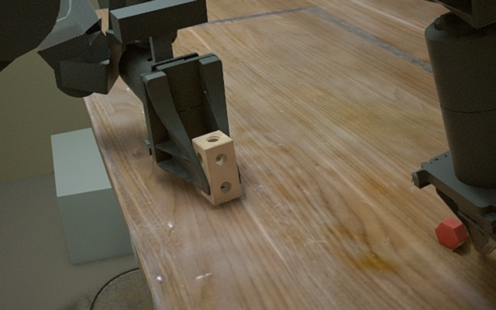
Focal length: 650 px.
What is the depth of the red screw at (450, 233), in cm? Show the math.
Real size ≈ 2.3 cm
Endpoints: (440, 223), (461, 244)
Size in pixels = sqrt((461 - 440)^2 + (244 - 223)^2) = 30 px
Distance = focal length * real size / size in pixels = 650 * 2.3 / 30 = 49.8 cm
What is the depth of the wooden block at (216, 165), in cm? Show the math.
Real size ≈ 6.7 cm
Endpoints: (211, 132), (223, 202)
Size in pixels = sqrt((223 - 211)^2 + (202 - 132)^2) = 71 px
Distance = focal length * real size / size in pixels = 650 * 6.7 / 71 = 61.3 cm
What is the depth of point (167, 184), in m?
0.657
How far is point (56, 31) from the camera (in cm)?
67.8
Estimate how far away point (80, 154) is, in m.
2.140
